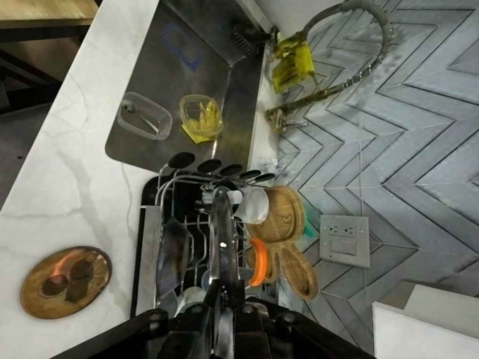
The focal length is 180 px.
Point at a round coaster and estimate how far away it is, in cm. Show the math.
Position in the image: (58, 298)
Edges: (50, 255), (78, 311)
Size in pixels = sqrt((78 - 50)^2 + (311 - 255)^2) = 63 px
Real size ≈ 10.2 cm
Depth = focal length * real size / size in pixels = 180 * 10.2 / 63 = 29.1 cm
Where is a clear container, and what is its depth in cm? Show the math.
Position in the image: (196, 112)
Edges: (196, 94), (206, 136)
Size in pixels = sqrt((206 - 196)^2 + (136 - 94)^2) = 43 px
Real size ≈ 17.2 cm
Depth = focal length * real size / size in pixels = 180 * 17.2 / 43 = 72.0 cm
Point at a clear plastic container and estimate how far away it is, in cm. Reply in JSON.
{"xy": [150, 109], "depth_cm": 61.3}
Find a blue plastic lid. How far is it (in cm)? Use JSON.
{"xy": [192, 65], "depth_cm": 77.6}
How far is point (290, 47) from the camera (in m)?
0.504
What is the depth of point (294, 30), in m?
0.826
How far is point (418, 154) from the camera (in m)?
0.454
